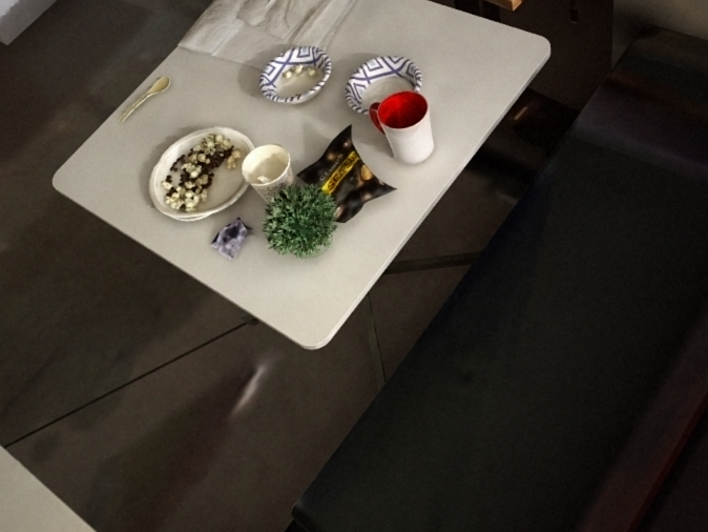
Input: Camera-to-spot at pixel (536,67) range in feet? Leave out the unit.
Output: 5.0
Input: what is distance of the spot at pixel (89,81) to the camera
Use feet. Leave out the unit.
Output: 9.8
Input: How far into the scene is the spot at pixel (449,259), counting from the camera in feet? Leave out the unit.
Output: 7.0
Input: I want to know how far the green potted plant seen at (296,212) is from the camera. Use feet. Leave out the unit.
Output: 4.3
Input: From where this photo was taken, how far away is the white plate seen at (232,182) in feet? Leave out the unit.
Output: 5.1
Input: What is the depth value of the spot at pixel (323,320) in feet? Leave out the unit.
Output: 4.4
